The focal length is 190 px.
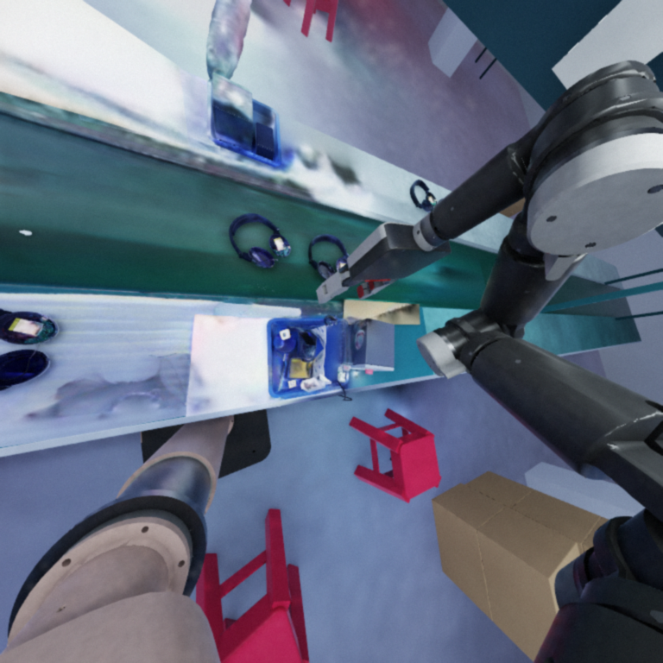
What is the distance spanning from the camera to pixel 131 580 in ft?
0.604

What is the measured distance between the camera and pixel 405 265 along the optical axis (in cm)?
33.9

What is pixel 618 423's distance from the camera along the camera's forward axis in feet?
0.470

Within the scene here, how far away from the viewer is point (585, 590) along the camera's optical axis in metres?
0.127

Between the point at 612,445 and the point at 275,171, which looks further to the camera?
the point at 275,171

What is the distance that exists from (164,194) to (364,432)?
1479mm

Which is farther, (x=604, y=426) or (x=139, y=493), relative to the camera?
(x=139, y=493)

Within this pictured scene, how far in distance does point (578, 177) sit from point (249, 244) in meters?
0.692

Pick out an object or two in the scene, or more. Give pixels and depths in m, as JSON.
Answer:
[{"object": "dark blue headphones", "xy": [26, 330], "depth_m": 0.389}, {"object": "red stool", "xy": [418, 450], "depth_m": 1.131}, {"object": "blue plastic tray", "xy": [336, 341], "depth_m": 0.696}, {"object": "dark box", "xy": [224, 94], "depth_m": 0.586}]

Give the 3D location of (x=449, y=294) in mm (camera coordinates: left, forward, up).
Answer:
(-629, 1036, 196)

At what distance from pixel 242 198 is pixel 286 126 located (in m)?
0.415

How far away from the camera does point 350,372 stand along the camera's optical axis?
701mm

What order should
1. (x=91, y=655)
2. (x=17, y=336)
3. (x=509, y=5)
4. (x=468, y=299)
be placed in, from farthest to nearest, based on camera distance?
(x=468, y=299), (x=509, y=5), (x=17, y=336), (x=91, y=655)

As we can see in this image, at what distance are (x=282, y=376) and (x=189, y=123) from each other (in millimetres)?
855

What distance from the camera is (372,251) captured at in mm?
292

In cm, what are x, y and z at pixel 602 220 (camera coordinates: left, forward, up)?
(-16.6, 11.9, 6.8)

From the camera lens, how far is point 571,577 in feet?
0.542

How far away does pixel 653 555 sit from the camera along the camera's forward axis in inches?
4.77
